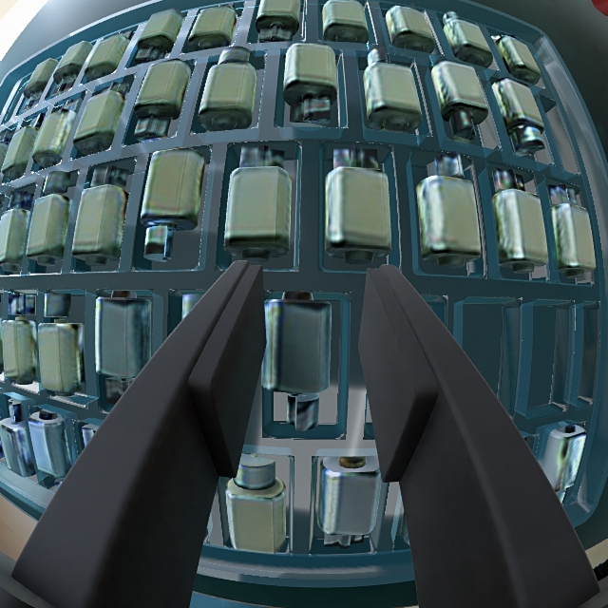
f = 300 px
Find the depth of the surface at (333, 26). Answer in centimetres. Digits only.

8.7

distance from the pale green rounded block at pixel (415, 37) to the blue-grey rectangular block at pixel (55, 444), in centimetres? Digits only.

22.6

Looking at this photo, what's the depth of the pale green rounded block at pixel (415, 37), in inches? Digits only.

3.5

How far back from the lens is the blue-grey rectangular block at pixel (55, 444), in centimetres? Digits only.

8.3

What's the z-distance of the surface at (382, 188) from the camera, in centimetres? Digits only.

8.2

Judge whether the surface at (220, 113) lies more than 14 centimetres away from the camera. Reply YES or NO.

NO

